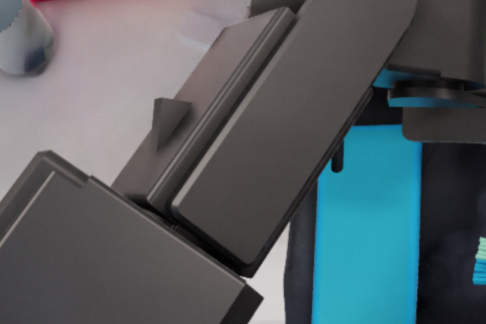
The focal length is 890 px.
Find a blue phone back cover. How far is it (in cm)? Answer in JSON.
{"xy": [379, 167], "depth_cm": 60.8}
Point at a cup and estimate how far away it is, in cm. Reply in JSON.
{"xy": [1, 40], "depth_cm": 84.4}
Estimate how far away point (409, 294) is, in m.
0.57
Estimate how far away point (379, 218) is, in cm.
59.5
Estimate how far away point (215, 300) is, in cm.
34.3
